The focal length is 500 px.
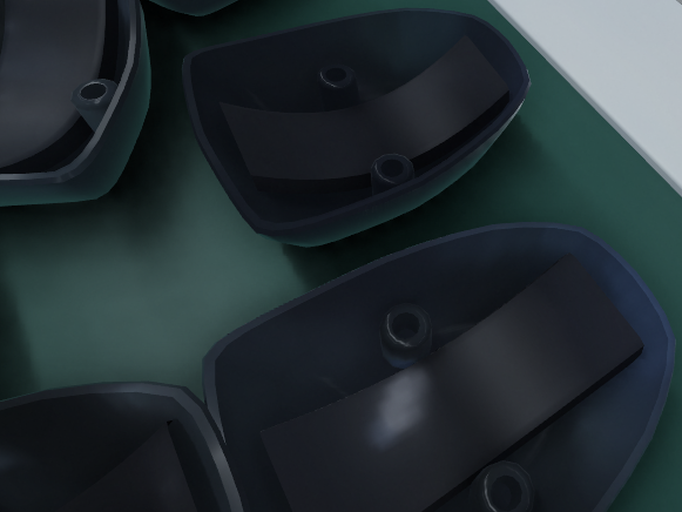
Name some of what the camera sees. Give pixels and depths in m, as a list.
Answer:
- black plastic shell (44,34): 0.089 m

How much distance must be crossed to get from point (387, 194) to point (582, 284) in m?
0.026

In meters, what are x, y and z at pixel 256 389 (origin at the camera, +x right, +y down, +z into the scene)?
(-0.007, 0.013, 0.056)

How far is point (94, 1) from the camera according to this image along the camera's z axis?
3.45 inches

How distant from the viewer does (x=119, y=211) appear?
0.083 m

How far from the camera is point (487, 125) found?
0.073 meters

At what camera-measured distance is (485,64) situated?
71mm

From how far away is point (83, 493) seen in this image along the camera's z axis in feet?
0.186

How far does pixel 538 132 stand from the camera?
0.265 feet

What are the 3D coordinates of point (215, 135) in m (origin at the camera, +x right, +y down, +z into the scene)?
(-0.014, -0.016, 0.070)

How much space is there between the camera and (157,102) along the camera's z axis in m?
0.093

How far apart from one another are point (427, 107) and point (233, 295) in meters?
0.039

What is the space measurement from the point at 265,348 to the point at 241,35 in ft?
0.218

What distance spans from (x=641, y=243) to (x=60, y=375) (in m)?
0.078

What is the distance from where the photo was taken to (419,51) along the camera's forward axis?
0.261 ft
